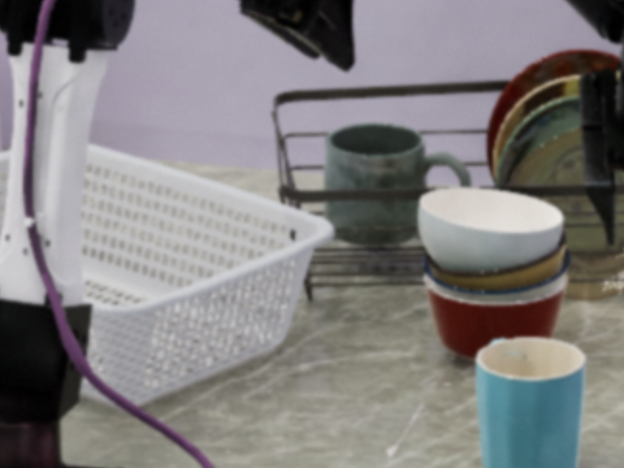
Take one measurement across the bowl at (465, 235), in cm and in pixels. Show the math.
Real span ≈ 11.4 cm
Edges: (420, 230), (562, 230)
Apparent span = 562 - 420 = 142 px
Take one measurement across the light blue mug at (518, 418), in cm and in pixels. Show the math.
Real span ≈ 7.8 cm
Edges: (478, 418), (581, 418)
Apparent span = 581 - 478 = 103 px
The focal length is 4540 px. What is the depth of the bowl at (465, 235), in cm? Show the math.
Depth = focal length * real span / apparent span = 4540 * 11.4 / 142 = 364.5 cm
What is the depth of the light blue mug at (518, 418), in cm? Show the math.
Depth = focal length * real span / apparent span = 4540 * 7.8 / 103 = 343.8 cm
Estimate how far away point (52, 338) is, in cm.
339.7
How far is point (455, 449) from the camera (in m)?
3.54
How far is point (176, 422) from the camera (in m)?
3.60
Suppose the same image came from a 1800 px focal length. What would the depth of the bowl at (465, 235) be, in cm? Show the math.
Depth = focal length * real span / apparent span = 1800 * 11.4 / 142 = 144.5 cm
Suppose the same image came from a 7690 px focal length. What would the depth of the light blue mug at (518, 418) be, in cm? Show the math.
Depth = focal length * real span / apparent span = 7690 * 7.8 / 103 = 582.3 cm
